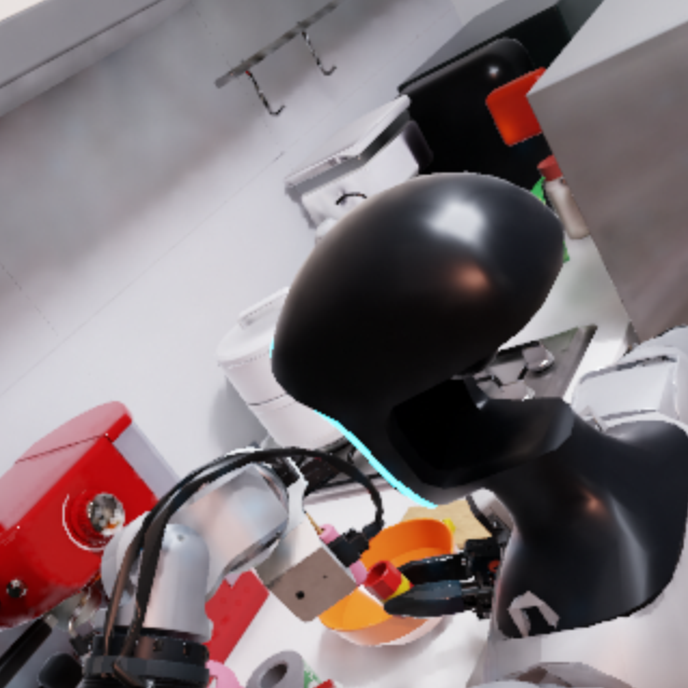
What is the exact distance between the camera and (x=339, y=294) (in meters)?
0.395

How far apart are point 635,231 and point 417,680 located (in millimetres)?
576

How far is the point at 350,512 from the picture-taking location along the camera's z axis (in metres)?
1.181

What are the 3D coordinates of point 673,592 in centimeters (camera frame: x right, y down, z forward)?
(15.1, 11.3, 40.4)

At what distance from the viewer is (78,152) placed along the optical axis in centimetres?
136.8

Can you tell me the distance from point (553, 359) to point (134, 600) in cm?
81.8

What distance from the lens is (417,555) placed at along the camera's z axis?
0.953 meters

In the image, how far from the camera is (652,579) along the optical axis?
403 millimetres

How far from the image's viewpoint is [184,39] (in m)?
1.577

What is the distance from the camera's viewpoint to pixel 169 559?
0.474 meters

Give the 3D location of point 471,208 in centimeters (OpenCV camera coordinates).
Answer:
(5.2, -5.2, 38.6)

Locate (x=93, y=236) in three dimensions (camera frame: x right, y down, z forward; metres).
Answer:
(-0.333, -0.136, 1.348)

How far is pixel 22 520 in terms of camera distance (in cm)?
90.8

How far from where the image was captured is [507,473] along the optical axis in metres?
0.434
